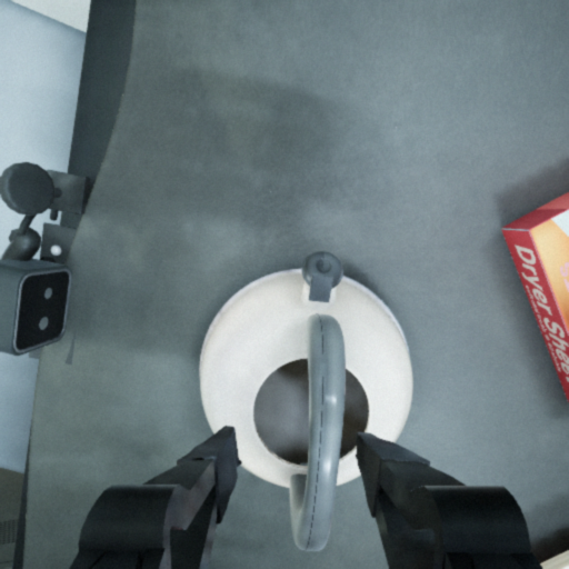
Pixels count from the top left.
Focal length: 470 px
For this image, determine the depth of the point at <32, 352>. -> 29.0 centimetres
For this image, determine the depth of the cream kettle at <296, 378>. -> 29.0 centimetres
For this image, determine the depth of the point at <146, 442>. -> 29.9 centimetres
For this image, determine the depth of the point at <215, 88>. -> 26.8 centimetres
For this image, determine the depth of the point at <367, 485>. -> 16.7 centimetres
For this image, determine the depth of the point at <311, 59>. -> 26.6 centimetres
